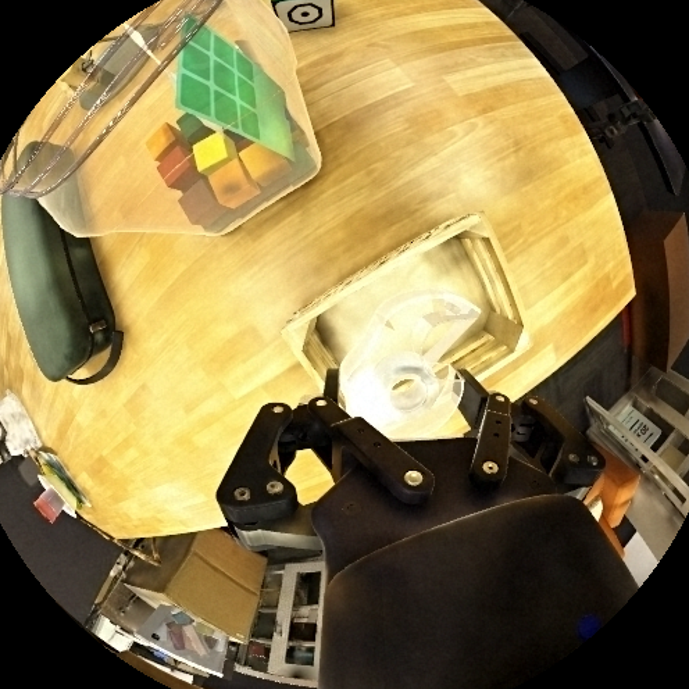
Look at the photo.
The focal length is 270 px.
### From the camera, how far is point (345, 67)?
Approx. 147 millimeters

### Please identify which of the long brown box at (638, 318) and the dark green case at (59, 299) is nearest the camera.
The dark green case

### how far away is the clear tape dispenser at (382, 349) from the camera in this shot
Approx. 136 millimeters

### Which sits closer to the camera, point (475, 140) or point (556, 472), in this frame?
Point (556, 472)

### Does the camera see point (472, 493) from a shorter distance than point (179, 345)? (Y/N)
Y

